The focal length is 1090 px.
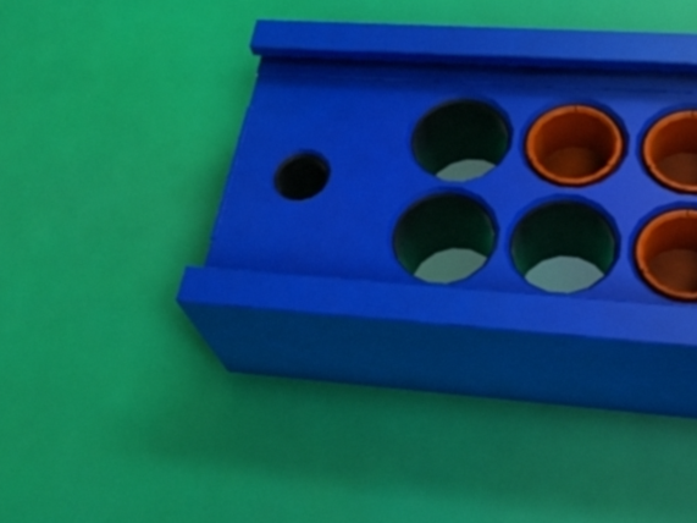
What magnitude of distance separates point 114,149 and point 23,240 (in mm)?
28

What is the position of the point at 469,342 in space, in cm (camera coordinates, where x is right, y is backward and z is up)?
(2.0, -18.0, -1.3)

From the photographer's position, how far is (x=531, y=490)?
19.1 centimetres

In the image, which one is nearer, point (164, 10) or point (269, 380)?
point (269, 380)

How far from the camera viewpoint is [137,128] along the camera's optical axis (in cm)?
24.8

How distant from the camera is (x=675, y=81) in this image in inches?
7.75

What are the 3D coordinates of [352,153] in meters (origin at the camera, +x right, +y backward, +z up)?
(0.001, -0.203, 0.020)

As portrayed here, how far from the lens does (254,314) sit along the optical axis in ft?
0.609

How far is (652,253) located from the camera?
193mm

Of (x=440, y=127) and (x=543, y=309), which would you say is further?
(x=440, y=127)

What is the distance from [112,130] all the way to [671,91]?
0.407ft

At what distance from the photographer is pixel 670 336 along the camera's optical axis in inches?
6.56

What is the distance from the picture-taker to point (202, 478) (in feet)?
0.671

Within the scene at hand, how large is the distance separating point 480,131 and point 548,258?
0.028 meters

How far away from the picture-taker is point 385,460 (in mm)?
199

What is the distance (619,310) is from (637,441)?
1.32 inches
